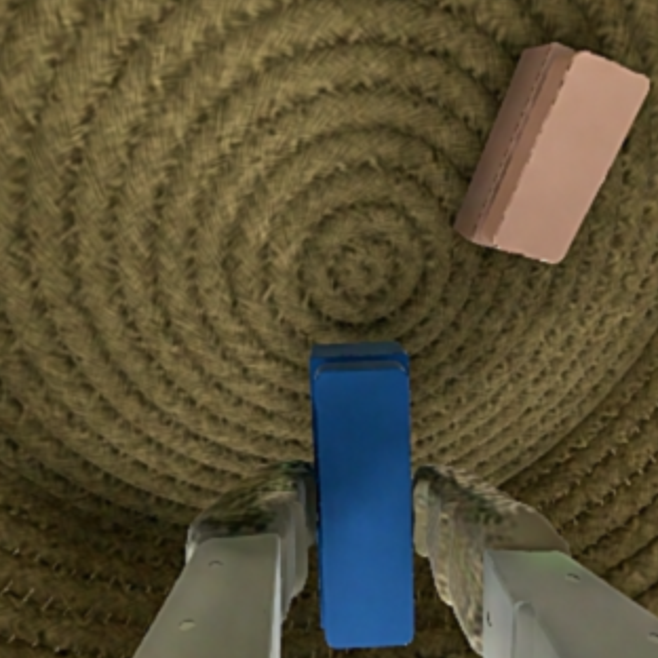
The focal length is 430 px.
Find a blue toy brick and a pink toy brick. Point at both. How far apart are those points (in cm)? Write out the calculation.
Blue toy brick: pixel (346, 536), depth: about 7.9 cm
Pink toy brick: pixel (530, 201), depth: about 8.1 cm
Offset in the image plane: about 7.1 cm
Depth offset = 8.1 - 7.9 = 0.2 cm
Distance = sqrt(offset in the image plane^2 + depth offset^2) = sqrt(7.1^2 + 0.2^2) = 7.1 cm
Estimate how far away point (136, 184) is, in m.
0.080
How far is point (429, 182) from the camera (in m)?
0.094
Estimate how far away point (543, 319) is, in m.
0.117
